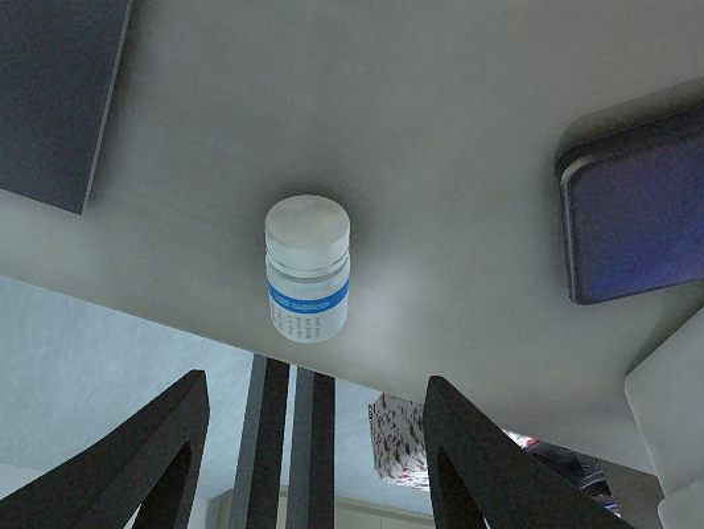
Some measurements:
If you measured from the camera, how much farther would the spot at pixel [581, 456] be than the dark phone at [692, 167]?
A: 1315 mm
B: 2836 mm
A: 1315 mm
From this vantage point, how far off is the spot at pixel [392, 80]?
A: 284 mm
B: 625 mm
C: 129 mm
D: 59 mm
C: 129 mm
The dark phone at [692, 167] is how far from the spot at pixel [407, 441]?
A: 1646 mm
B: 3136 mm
A: 1646 mm
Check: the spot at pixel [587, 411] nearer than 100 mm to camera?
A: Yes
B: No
B: No
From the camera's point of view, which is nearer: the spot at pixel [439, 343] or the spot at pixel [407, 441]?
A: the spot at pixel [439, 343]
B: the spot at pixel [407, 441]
A: the spot at pixel [439, 343]
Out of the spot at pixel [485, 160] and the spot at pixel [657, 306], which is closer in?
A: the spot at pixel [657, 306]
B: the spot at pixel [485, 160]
B: the spot at pixel [485, 160]
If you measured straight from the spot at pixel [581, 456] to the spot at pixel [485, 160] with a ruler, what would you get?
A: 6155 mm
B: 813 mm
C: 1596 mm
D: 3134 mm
C: 1596 mm
